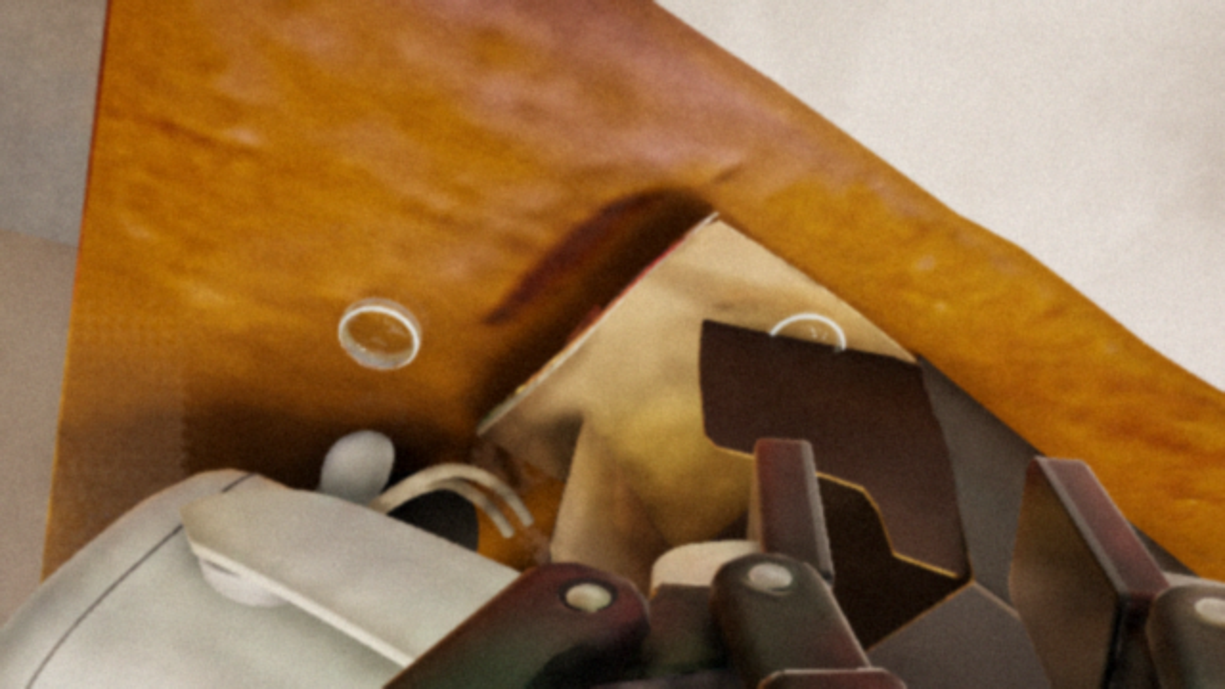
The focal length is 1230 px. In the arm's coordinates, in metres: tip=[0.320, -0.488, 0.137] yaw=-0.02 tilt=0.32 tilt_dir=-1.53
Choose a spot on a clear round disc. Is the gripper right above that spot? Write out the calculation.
Clear round disc: at (802, 326)
Going straight down, the gripper lands at: (845, 169)
Error right in the image ~ -0.005 m
Error up in the image ~ -0.034 m
Image right, in the arm's axes = (cos(yaw), sin(yaw)) = (cos(-0.02), sin(-0.02)) = (1.000, -0.020)
Image up, in the arm's axes = (-sin(yaw), cos(yaw)) = (0.020, 1.000)
Move = error right * image right + error up * image up = -0.005 * (1.000, -0.020) + (-0.034) * (0.020, 1.000) = (-0.006, -0.034) m
New position = tip + move = (0.320, -0.488) + (-0.006, -0.034) = (0.314, -0.522) m
Length of the move = sqrt((-0.006)**2 + (-0.034)**2) = 0.035 m
Lined up (within 0.02 m)? 0.035 >= 0.02, so no
